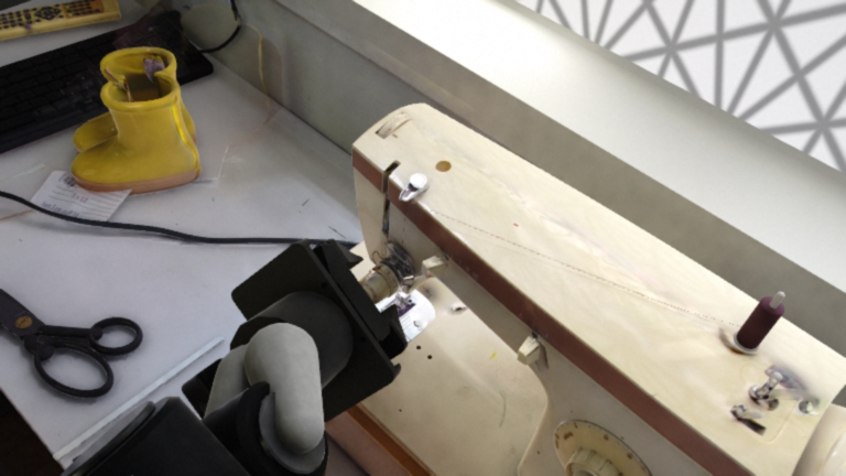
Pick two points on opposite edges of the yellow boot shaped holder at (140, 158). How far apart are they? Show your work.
True size ≈ 16.3 cm
Opposite edges: (118, 49), (139, 194)
Size in pixels = √((139 − 118)² + (194 − 49)²) = 147 px
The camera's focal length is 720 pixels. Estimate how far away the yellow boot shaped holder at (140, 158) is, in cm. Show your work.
Distance from the camera = focal length × true size ÷ size in pixels = 720 × 16.3 ÷ 147 = 79.8 cm
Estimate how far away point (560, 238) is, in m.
0.458
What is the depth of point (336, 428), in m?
0.630
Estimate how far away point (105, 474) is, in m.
0.264
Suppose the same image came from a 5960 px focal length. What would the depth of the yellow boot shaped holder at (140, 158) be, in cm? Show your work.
Distance from the camera = focal length × true size ÷ size in pixels = 5960 × 16.3 ÷ 147 = 660.9 cm
